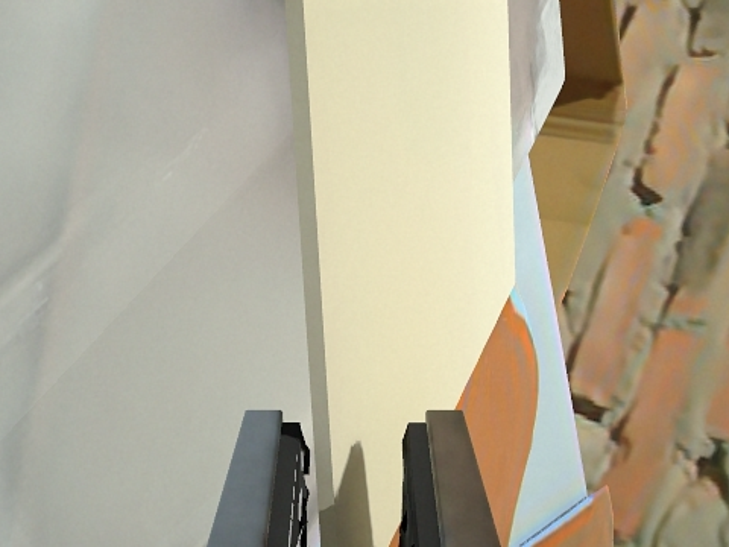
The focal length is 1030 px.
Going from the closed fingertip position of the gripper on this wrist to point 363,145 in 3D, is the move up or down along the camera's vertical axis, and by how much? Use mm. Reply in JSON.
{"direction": "up", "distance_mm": 41}

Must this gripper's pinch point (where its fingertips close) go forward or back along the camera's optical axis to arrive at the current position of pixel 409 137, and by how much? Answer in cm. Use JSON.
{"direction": "forward", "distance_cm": 3.2}

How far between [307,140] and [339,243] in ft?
0.05

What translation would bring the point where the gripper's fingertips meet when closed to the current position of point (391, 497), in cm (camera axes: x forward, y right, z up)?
(1.8, 0.5, -0.3)

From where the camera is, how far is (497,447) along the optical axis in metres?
0.39

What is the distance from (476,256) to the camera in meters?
0.21

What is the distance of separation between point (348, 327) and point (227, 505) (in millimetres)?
26

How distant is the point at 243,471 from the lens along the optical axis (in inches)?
3.95

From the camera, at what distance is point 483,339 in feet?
0.74

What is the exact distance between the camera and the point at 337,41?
11.0 cm

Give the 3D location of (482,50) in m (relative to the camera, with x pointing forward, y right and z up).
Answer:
(0.227, 0.026, 0.049)

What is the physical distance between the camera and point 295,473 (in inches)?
4.00

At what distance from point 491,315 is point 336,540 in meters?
0.14

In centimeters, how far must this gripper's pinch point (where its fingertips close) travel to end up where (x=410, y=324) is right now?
3.7

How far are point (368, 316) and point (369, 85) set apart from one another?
1.09 inches

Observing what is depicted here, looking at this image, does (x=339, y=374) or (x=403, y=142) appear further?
(x=403, y=142)

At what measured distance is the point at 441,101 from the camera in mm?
174

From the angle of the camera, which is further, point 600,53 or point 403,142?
point 600,53

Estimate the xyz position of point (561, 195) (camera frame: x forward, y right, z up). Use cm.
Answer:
(104.1, 19.9, 7.9)

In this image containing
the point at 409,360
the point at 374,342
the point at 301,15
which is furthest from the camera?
the point at 409,360

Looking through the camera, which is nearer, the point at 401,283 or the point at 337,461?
the point at 337,461

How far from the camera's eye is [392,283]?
13.5cm

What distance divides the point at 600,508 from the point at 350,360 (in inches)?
20.22

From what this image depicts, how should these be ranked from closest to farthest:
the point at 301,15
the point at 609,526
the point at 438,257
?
the point at 301,15 → the point at 438,257 → the point at 609,526

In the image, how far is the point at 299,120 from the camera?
0.10 metres

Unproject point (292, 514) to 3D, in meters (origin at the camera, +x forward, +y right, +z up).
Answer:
(0.097, -0.007, -0.023)
